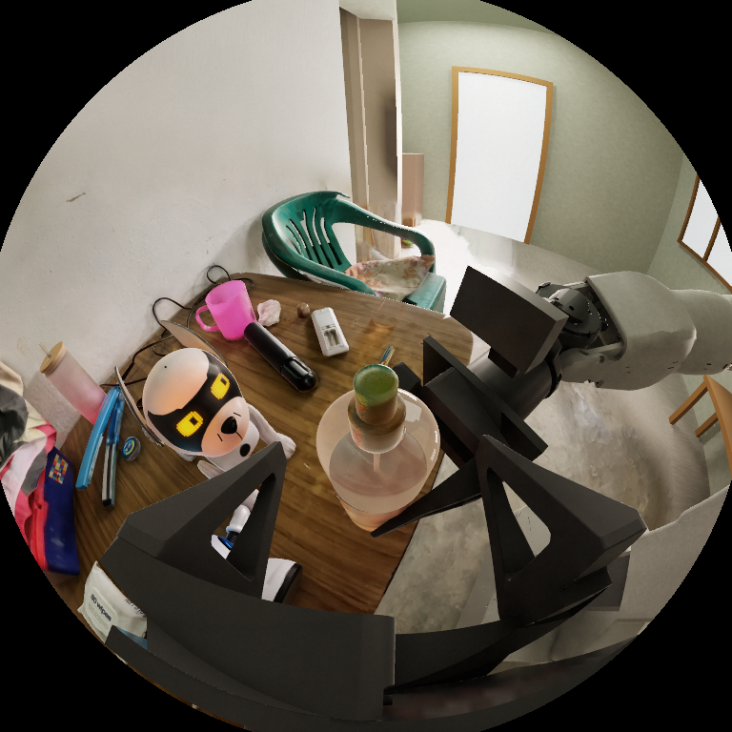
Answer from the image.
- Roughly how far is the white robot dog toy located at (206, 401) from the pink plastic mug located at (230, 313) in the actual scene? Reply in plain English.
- 12.3 in or so.
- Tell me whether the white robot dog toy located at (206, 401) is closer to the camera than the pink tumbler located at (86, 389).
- Yes
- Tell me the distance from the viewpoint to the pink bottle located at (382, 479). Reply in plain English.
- It's roughly 3.2 in from the lens.
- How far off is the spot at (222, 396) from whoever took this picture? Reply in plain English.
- I'd estimate 7.3 in.
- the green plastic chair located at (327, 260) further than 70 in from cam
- No
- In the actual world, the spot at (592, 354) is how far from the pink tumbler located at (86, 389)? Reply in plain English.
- Looks like 28.0 in.
